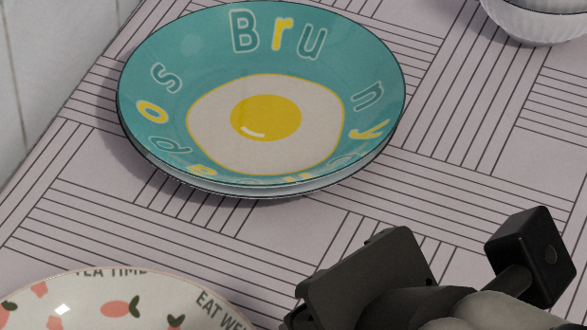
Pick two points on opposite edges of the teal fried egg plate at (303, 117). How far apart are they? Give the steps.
Actual size ≈ 19.8 cm
Edge pixels: (116, 93), (405, 93)
Size in the image = 405 − 116 = 289 px
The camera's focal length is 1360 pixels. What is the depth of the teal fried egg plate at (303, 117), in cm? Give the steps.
Depth = focal length × actual size / size in the image = 1360 × 19.8 / 289 = 93.2 cm
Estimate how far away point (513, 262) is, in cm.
66.2
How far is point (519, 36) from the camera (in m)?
1.005
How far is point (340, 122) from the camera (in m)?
0.942
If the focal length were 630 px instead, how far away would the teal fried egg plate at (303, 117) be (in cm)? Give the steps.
Depth = focal length × actual size / size in the image = 630 × 19.8 / 289 = 43.2 cm
